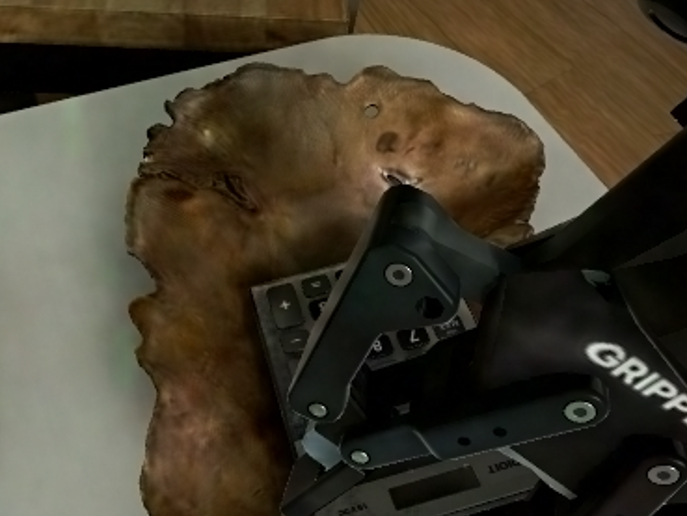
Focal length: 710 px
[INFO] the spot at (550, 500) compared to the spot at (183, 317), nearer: spot at (550, 500)
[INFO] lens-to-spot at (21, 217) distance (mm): 411
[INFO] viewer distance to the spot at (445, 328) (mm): 339
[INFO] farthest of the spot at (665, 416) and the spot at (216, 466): spot at (216, 466)
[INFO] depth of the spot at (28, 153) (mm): 442
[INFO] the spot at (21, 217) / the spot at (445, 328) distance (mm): 255
